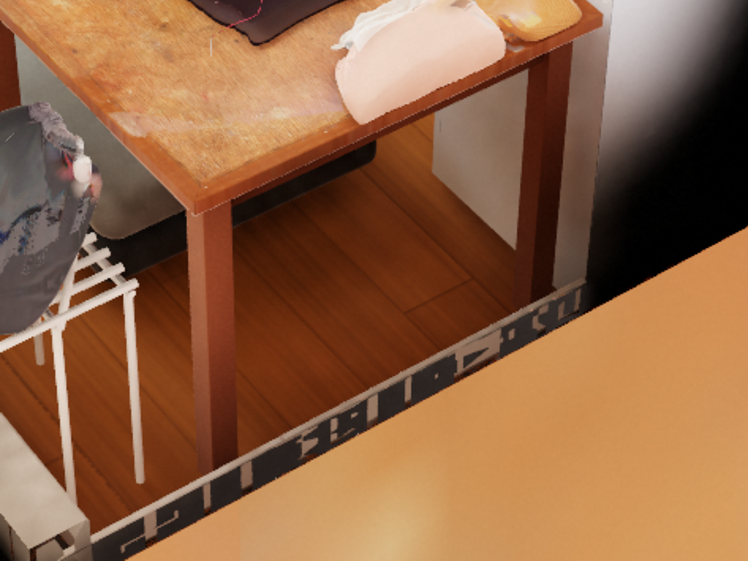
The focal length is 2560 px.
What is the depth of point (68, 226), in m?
3.192
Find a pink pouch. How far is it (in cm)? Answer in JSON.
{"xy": [434, 57], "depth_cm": 324.8}
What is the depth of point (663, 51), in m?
3.554
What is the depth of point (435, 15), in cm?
327.5
